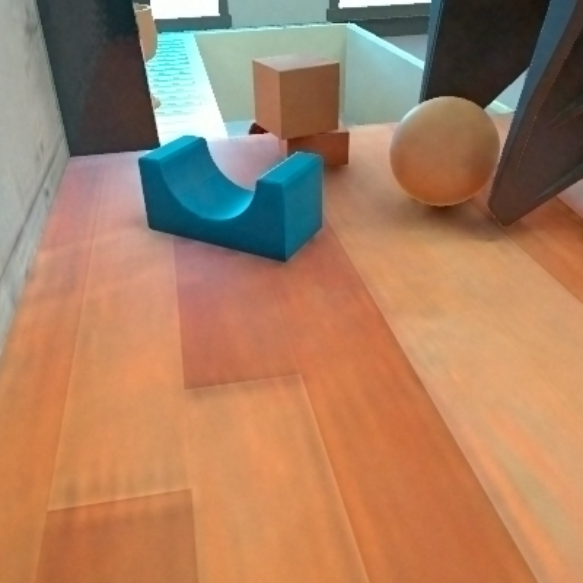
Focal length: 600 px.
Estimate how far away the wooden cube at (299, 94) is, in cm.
27.9
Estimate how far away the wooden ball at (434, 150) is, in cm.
21.8
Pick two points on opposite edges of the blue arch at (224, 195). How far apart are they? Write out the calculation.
True size ≈ 6.6 cm
Opposite edges: (141, 183), (321, 211)
Size in pixels = √((321 - 141)² + (211 - 183)²) = 182 px
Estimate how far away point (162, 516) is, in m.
0.122
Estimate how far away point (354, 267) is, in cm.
20.3
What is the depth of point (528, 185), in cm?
20.2
